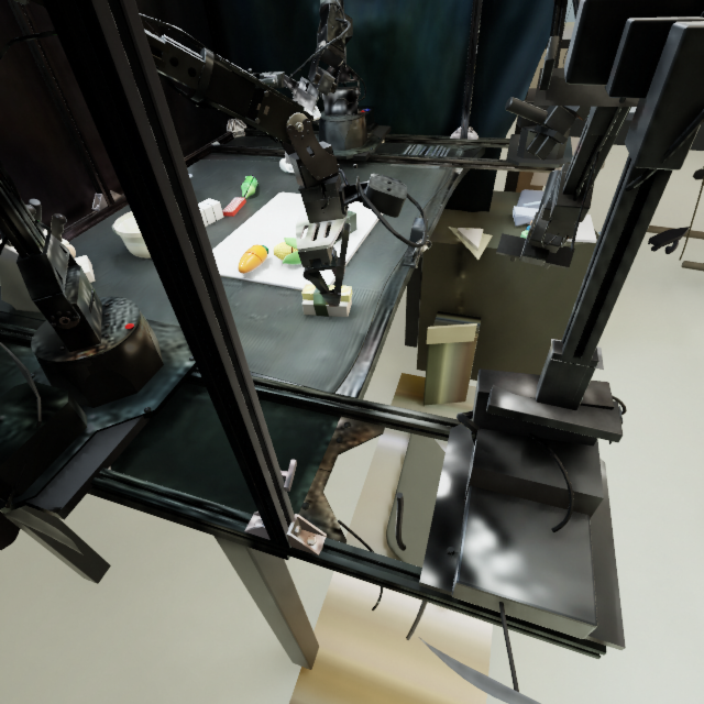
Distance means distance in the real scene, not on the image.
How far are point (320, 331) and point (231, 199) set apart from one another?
1.879 ft

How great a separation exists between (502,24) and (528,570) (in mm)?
1255

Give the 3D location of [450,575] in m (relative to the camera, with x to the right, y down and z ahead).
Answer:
(0.083, 0.189, 0.362)

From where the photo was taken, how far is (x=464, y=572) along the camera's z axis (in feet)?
1.100

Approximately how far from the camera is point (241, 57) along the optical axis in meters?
1.288

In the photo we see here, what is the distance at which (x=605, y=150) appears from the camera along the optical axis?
336 mm

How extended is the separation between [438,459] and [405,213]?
0.750m

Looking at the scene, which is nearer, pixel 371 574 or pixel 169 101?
pixel 371 574

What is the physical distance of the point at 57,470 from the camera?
461 millimetres

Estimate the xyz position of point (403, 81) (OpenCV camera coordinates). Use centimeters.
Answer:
(14.6, -77.1, 122.4)

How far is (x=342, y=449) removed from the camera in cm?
49.1

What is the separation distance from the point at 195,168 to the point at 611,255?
4.013 feet

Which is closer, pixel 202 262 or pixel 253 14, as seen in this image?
pixel 202 262

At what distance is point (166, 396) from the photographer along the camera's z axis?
53.2 centimetres

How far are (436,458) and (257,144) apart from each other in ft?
3.702

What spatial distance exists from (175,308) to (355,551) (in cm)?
28.2

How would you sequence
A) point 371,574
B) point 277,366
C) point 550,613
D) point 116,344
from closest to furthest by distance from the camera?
point 550,613 → point 371,574 → point 116,344 → point 277,366

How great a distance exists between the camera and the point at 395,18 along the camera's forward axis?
1.136 metres

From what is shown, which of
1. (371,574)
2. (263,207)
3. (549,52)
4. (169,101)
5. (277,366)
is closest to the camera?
(549,52)

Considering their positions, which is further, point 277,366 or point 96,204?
point 96,204

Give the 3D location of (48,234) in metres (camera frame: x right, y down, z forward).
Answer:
(-0.330, -0.128, 0.467)

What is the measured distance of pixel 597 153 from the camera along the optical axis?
33.1 cm

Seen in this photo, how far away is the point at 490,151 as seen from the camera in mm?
1262
